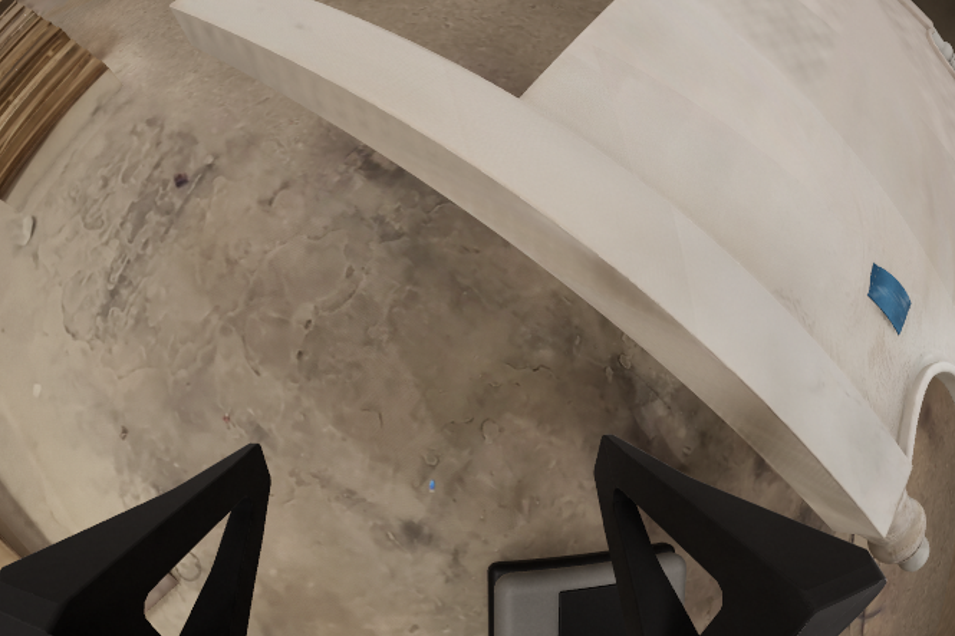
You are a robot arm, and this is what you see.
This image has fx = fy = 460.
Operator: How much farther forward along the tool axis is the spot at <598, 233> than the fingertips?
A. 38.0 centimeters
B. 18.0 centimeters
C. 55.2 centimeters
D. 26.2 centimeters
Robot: D
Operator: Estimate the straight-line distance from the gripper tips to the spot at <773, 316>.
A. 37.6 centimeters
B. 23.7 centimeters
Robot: A
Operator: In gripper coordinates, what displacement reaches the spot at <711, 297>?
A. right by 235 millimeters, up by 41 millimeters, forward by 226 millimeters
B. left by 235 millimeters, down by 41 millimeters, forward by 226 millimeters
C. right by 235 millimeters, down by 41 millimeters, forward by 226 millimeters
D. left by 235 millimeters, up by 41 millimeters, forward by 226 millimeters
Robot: C
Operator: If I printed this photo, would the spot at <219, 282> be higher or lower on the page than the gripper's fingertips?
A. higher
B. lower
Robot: A
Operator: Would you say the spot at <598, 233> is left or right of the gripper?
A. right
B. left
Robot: A
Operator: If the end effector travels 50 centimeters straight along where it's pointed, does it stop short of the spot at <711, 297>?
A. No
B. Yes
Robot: A
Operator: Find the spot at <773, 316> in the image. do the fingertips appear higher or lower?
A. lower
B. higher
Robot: A
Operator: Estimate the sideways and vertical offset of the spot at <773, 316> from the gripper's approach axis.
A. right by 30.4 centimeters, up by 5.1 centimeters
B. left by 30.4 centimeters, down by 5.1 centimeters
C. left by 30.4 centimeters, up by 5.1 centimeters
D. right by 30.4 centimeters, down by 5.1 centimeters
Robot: D
